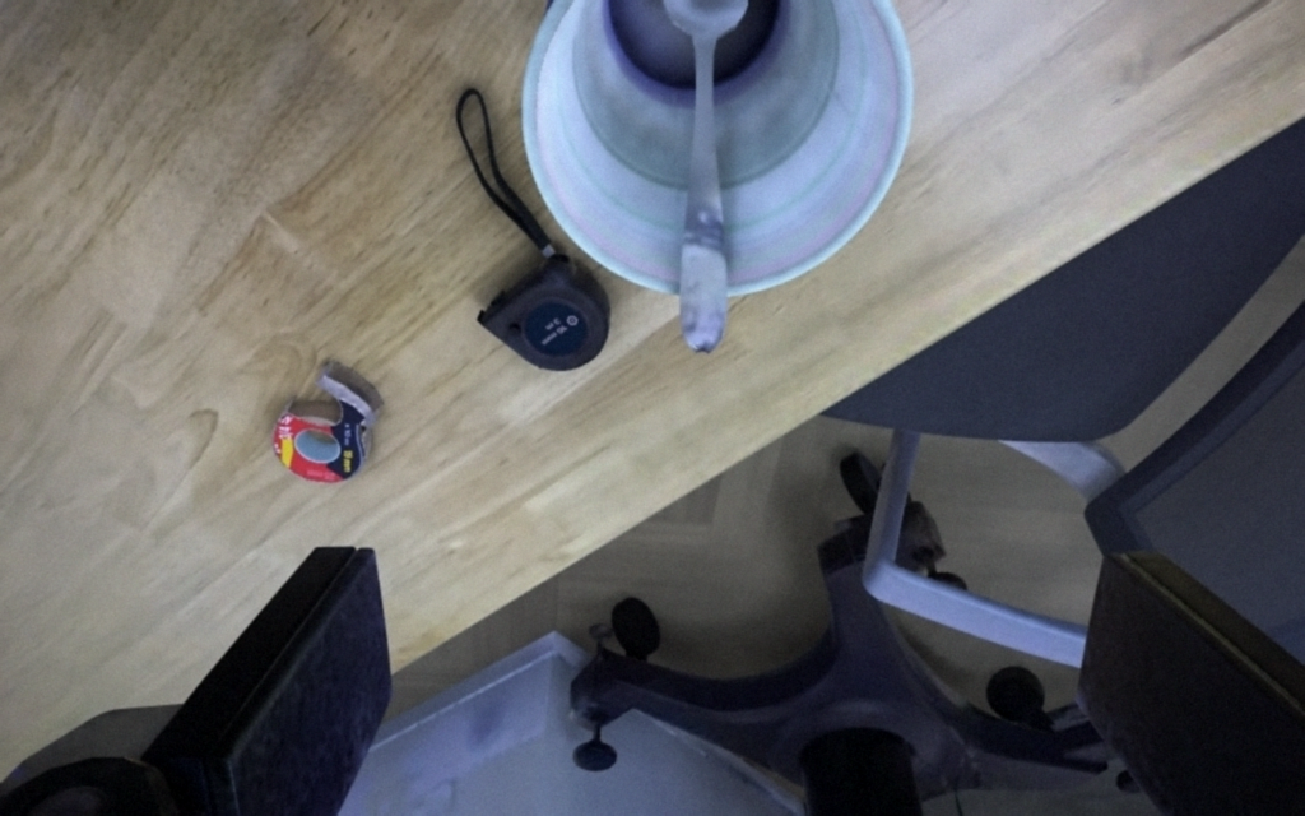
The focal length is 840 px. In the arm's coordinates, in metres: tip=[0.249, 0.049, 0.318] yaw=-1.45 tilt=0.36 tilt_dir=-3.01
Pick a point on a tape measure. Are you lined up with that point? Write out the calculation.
Tape measure: at (549, 314)
Where the gripper would land: (678, 48)
Gap right in the image ≈ -0.067 m
Gap up in the image ≈ -0.163 m
Image right, in the arm's axes = (cos(yaw), sin(yaw)) = (cos(-1.45), sin(-1.45)) = (0.121, -0.993)
Image up, in the arm's axes = (-sin(yaw), cos(yaw)) = (0.993, 0.121)
Move = gap right × image right + gap up × image up = -0.067 × (0.121, -0.993) + (-0.163) × (0.993, 0.121) = (-0.170, 0.047) m
New position = tip + move = (0.249, 0.049) + (-0.170, 0.047) = (0.079, 0.096) m
Length of the move = √((-0.170)² + 0.047²) = 0.176 m
Lined up (within 0.02 m)? 0.176 ≥ 0.02, so no
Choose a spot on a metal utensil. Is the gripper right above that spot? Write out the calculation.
Metal utensil: at (700, 264)
Where the gripper would land: (678, 48)
Gap right in the image ≈ 0.003 m
Gap up in the image ≈ -0.020 m
Image right, in the arm's axes = (cos(yaw), sin(yaw)) = (cos(-1.45), sin(-1.45)) = (0.121, -0.993)
Image up, in the arm's axes = (-sin(yaw), cos(yaw)) = (0.993, 0.121)
Move = gap right × image right + gap up × image up = 0.003 × (0.121, -0.993) + (-0.020) × (0.993, 0.121) = (-0.019, -0.005) m
New position = tip + move = (0.249, 0.049) + (-0.019, -0.005) = (0.230, 0.044) m
Length of the move = √((-0.019)² + (-0.005)²) = 0.01965 m
Lined up (within 0.02 m)? 0.01965 < 0.02, so yes
